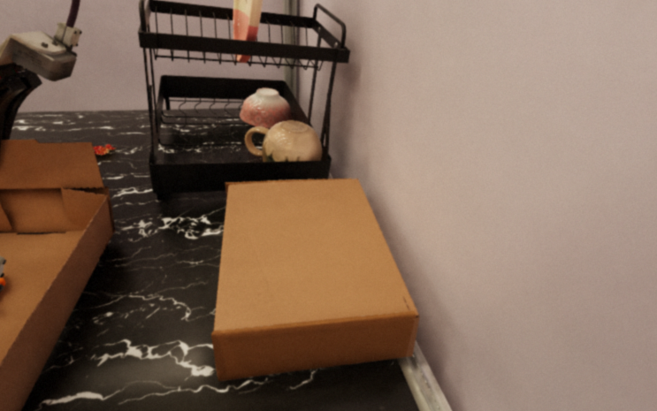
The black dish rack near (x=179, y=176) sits 58 centimetres from the camera.
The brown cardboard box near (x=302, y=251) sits 42 centimetres from the camera.
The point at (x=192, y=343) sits 39 centimetres from the camera.
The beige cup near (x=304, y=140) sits 63 centimetres from the camera.
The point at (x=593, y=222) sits 22 centimetres from the camera.
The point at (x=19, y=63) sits 39 centimetres from the camera.
